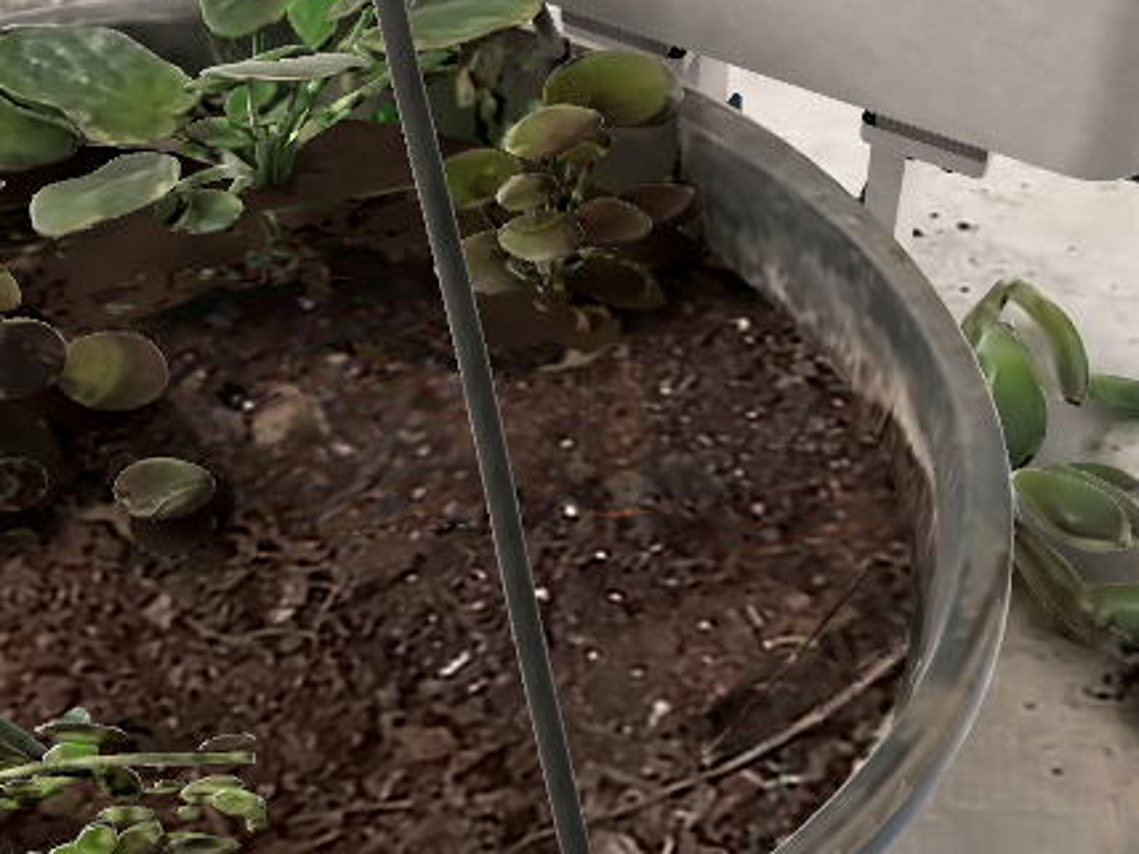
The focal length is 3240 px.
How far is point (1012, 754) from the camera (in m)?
0.650
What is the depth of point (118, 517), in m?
0.560
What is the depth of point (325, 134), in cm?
63.3
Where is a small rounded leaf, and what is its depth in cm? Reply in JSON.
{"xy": [139, 488], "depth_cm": 55.4}
